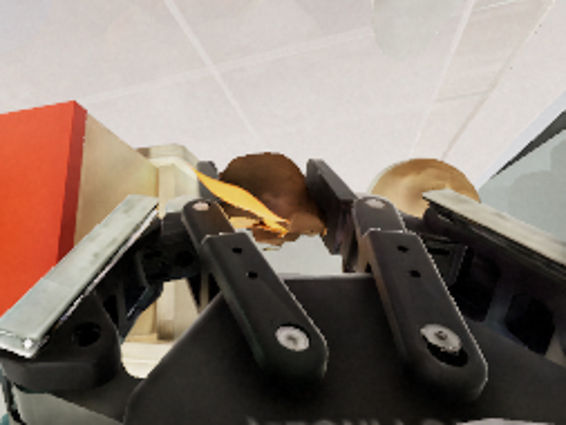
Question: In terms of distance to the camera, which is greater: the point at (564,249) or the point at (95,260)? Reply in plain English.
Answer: It's the point at (564,249).

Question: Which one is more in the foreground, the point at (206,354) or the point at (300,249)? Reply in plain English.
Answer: The point at (206,354) is nearer.

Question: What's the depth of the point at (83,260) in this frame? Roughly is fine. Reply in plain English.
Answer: Depth: 0.08 m.

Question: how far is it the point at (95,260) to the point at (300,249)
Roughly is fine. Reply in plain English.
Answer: Around 1.13 m.

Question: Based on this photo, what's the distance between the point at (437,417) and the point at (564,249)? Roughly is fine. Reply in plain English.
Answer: Close to 0.06 m.

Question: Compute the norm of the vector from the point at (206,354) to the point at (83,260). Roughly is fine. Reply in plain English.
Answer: roughly 0.03 m

